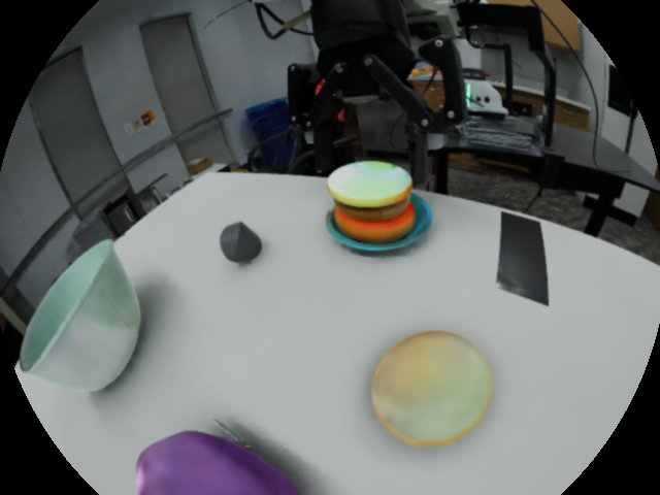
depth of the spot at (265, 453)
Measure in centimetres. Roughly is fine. 9
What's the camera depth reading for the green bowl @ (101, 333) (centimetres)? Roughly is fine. 10
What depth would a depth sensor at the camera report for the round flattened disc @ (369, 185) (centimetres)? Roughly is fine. 17
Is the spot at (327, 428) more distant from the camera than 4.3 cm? Yes
